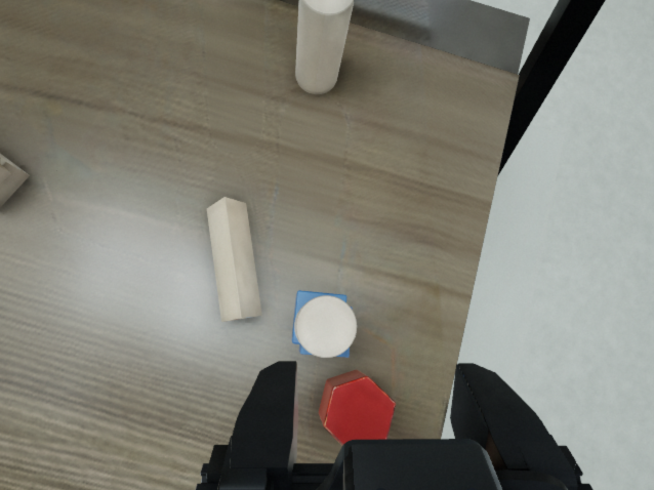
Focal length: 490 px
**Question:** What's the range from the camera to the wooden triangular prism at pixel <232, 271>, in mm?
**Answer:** ~298 mm.

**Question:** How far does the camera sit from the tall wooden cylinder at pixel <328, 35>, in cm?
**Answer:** ~27.2 cm.

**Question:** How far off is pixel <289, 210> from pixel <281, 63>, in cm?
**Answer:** ~10.7 cm.

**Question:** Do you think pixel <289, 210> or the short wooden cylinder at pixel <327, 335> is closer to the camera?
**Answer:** The short wooden cylinder at pixel <327, 335>.

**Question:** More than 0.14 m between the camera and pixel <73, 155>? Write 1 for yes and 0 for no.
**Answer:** 1

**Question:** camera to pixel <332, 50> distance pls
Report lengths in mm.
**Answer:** ~289 mm.

